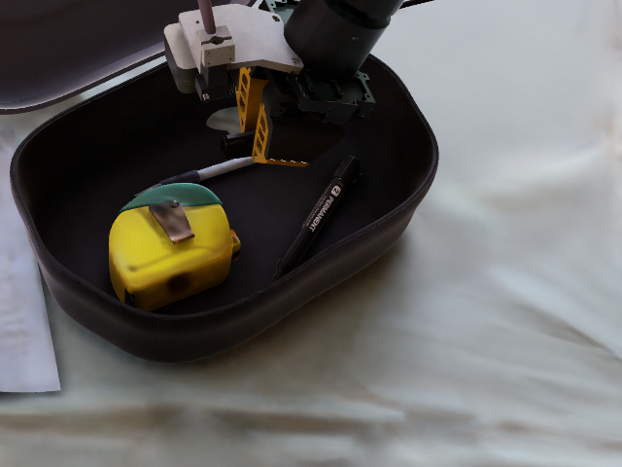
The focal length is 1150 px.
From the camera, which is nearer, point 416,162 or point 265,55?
point 265,55

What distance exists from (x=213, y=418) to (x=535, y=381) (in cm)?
22.4

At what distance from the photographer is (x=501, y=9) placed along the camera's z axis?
1034mm

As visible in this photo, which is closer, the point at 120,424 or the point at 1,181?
the point at 120,424

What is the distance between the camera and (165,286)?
76.7 centimetres

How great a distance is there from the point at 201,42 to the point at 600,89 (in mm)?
429

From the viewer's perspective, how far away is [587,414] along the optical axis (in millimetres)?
782

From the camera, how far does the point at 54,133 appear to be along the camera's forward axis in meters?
0.798

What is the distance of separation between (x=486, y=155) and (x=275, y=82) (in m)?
0.241

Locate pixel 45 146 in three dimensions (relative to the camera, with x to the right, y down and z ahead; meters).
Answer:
(-0.184, -0.060, 0.796)

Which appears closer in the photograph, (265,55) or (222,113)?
(265,55)

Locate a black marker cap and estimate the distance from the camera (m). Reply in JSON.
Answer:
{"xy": [238, 150], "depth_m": 0.810}

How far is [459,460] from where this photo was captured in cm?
75.0

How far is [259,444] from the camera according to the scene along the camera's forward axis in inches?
29.01

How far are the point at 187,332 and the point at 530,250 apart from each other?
294 millimetres

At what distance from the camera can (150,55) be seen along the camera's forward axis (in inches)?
33.05

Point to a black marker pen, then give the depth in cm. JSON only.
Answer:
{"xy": [349, 168], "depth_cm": 86.7}

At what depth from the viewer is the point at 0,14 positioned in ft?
2.669

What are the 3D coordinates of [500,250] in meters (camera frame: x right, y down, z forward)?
(0.142, 0.013, 0.866)
